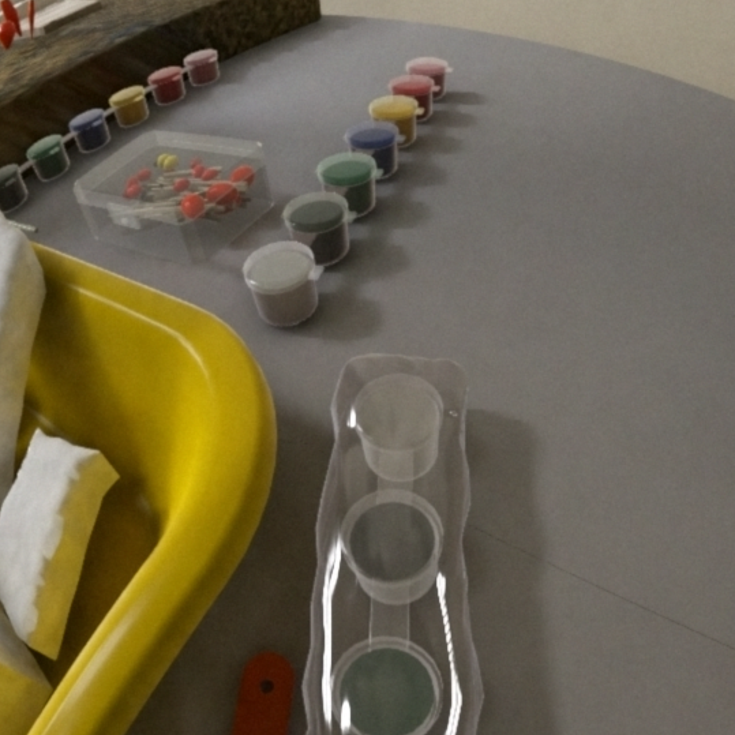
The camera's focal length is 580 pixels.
In camera coordinates, the wrapped paint pot strip seen at (371, 685) has a depth of 95 millimeters.
In camera coordinates, the spot at (156, 722) has a depth of 114 millimeters.
In camera coordinates, the spot at (216, 651) has a depth of 125 millimeters.
In camera coordinates, the spot at (734, 720) has a depth of 97 millimeters.
